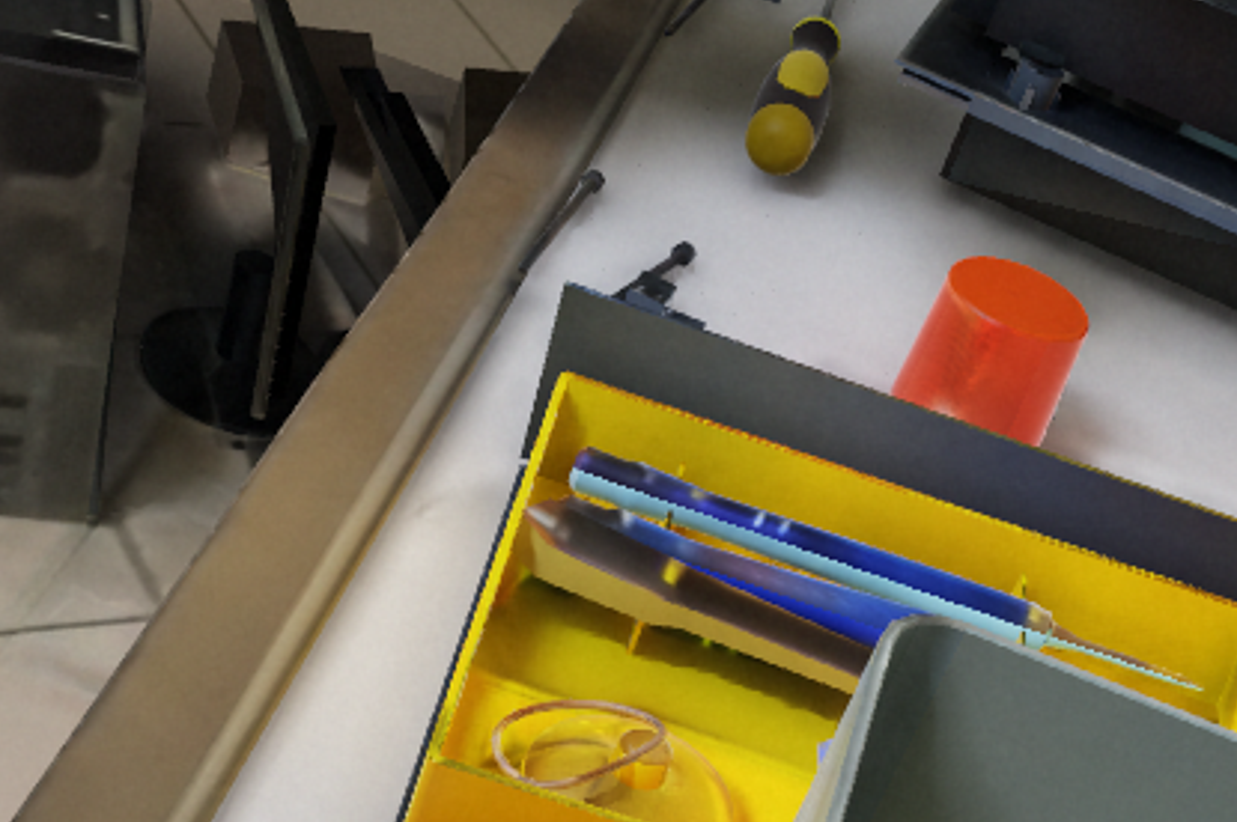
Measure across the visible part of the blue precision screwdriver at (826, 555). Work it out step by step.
Actual size ≈ 12.6 cm
Edge pixels: (572, 464), (1200, 690)
Apparent size = √((1200 - 572)² + (690 - 464)²) = 667 px
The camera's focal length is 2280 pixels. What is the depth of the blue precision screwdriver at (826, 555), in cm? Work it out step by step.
Depth = focal length × actual size / apparent size = 2280 × 12.6 / 667 = 43.1 cm
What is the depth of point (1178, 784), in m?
0.26
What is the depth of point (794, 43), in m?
0.63
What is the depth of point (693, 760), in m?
0.38
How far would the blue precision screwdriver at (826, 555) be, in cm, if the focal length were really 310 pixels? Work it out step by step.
Depth = focal length × actual size / apparent size = 310 × 12.6 / 667 = 5.9 cm
